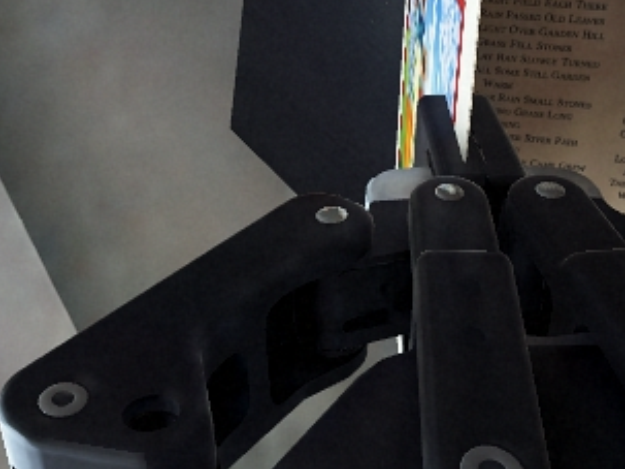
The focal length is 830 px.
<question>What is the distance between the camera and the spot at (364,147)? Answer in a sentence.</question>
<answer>It's about 51.1 centimetres away.</answer>
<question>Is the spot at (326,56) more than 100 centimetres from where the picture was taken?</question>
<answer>Nope</answer>
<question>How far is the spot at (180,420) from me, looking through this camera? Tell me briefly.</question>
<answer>Depth: 8.5 centimetres.</answer>
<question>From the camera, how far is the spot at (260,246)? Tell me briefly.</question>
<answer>Roughly 11.3 centimetres.</answer>
